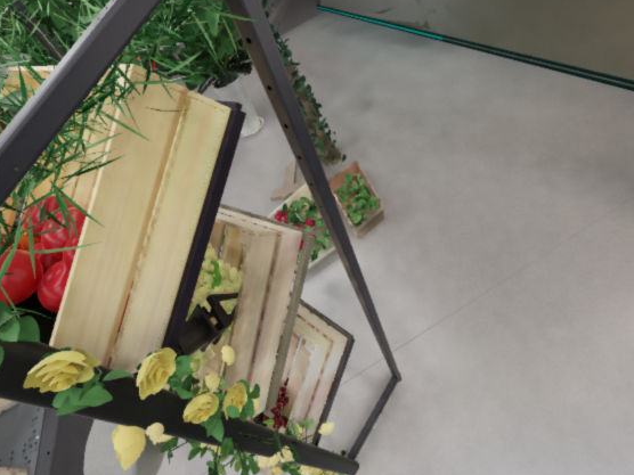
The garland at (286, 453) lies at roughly 27.8 inches from the camera.
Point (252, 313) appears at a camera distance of 23.2 inches.
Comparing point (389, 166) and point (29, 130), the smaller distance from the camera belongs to point (29, 130).
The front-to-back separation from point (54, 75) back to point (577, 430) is 39.5 inches.
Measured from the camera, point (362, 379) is 56.3 inches away.
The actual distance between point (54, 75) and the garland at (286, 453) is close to 29.7 inches.
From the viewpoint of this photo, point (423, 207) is 72.3 inches away.
